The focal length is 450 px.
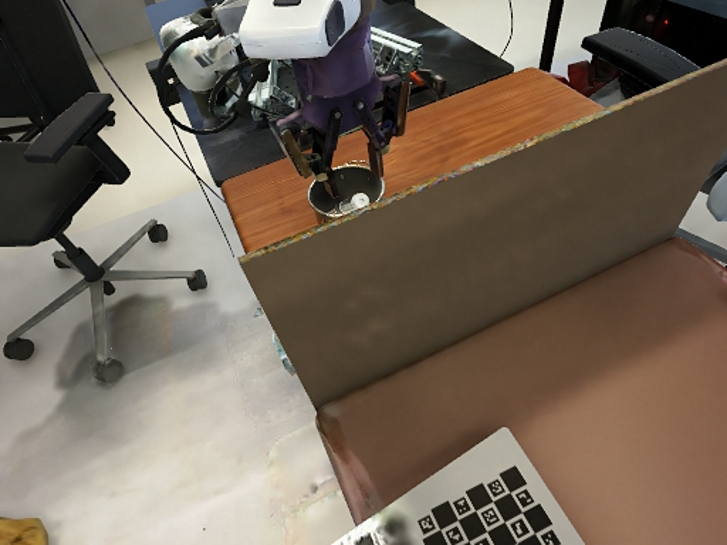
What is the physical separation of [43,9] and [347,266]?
47.72 inches

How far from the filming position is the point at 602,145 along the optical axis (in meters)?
0.453

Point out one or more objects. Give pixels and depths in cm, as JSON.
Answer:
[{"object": "upright brown panel", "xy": [402, 270], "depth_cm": 45.6}]

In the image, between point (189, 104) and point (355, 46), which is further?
point (189, 104)

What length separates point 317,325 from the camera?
18.16 inches

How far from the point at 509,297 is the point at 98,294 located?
1.414 m

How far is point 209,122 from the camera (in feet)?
2.870

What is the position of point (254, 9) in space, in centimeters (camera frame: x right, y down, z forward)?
(-7.7, -18.7, 32.0)

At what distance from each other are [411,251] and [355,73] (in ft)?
0.553

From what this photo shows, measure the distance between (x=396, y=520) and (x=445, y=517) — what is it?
1.91 inches

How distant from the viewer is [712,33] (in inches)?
60.51

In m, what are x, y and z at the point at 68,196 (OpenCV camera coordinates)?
(-0.769, -0.198, 1.175)

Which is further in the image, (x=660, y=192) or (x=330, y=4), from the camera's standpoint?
(x=660, y=192)

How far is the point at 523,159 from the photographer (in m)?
0.418

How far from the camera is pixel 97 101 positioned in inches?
45.72

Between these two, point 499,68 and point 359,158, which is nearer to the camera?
point 359,158

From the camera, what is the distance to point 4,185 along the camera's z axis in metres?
1.227

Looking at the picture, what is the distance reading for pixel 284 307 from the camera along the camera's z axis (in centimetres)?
41.9
